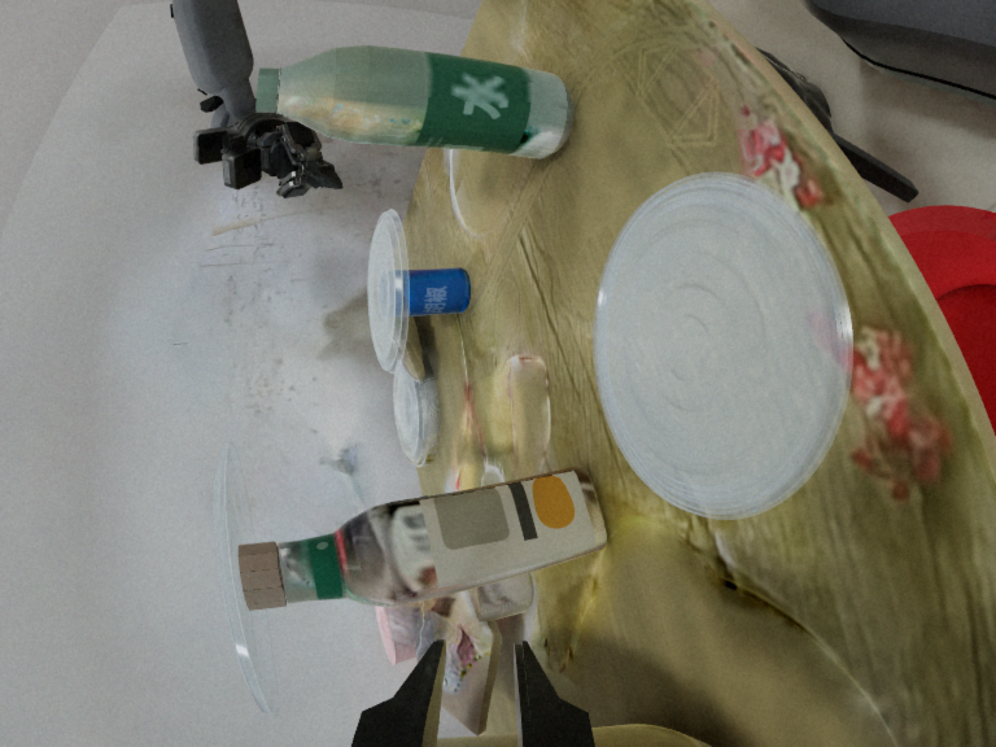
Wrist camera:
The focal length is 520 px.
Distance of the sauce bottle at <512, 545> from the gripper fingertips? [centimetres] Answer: Around 14.2 centimetres.
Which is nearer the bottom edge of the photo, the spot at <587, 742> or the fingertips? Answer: The spot at <587, 742>.
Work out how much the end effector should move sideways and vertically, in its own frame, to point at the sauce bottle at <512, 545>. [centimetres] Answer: 1.2 centimetres right, 3.9 centimetres down.
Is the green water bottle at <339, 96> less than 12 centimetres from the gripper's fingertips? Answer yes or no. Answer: No.
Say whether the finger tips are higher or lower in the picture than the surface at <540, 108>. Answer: Lower.
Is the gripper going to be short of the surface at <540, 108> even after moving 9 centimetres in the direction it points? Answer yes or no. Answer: Yes.
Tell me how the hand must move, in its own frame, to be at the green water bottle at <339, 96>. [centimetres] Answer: 7.7 centimetres left, 19.2 centimetres up, 13.9 centimetres forward.
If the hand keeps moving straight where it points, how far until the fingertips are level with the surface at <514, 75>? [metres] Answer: Around 0.176 metres.
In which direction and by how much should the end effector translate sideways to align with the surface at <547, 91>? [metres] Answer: 0.033 metres right.
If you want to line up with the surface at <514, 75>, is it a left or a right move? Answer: Right.
